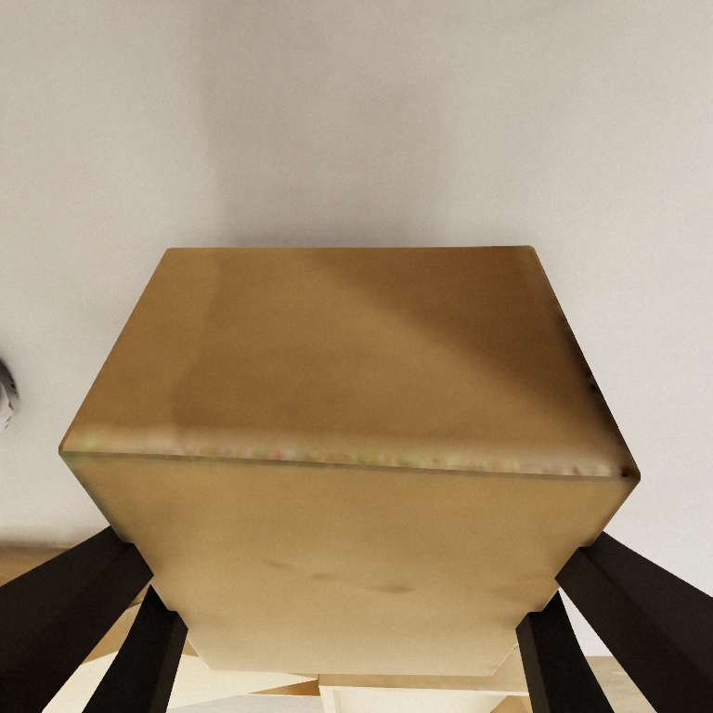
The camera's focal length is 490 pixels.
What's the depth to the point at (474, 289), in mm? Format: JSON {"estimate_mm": 83}
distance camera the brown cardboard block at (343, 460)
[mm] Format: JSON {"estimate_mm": 61}
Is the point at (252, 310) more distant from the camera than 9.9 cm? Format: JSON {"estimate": false}
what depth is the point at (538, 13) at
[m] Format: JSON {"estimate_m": 0.082}
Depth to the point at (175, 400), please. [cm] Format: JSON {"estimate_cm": 6.6}
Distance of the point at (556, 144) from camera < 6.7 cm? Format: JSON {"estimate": false}
